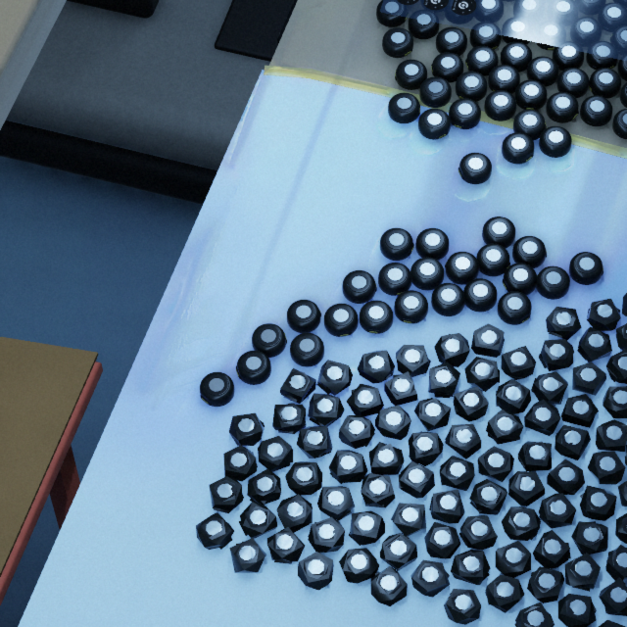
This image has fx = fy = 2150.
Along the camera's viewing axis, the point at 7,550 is 6.8 ft out.
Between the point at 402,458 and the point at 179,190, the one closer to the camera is the point at 402,458.
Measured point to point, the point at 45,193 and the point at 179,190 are 0.7 ft apart.
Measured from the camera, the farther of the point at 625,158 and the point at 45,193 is the point at 45,193.
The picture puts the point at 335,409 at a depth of 6.0 ft.
